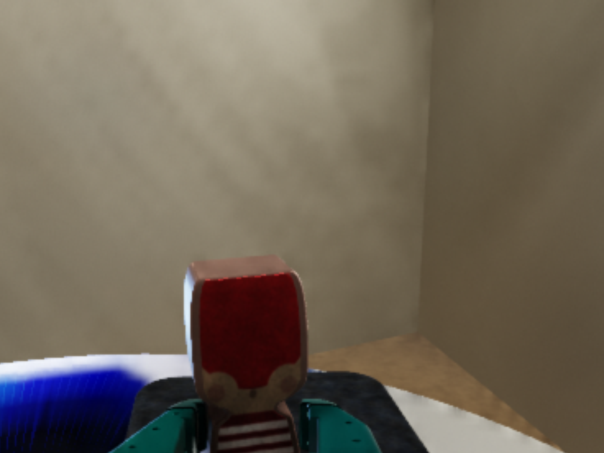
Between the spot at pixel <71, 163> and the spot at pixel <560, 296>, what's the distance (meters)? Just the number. 1.53
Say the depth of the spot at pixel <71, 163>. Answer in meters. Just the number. 1.86
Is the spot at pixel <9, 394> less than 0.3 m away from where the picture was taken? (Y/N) N
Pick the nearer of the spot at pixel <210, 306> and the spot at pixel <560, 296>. spot at pixel <210, 306>
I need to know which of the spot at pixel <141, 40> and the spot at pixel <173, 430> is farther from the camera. spot at pixel <141, 40>
